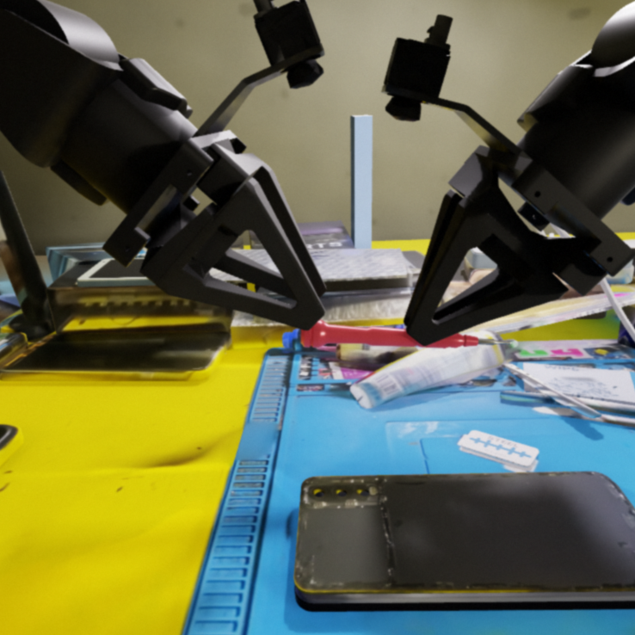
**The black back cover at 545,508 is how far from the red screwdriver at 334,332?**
~5.4 inches.

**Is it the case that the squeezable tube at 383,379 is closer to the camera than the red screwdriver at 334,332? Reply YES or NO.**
NO.

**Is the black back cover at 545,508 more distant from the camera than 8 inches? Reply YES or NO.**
YES.

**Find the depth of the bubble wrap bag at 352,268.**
~18.9 inches.

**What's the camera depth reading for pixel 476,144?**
~33.7 inches.

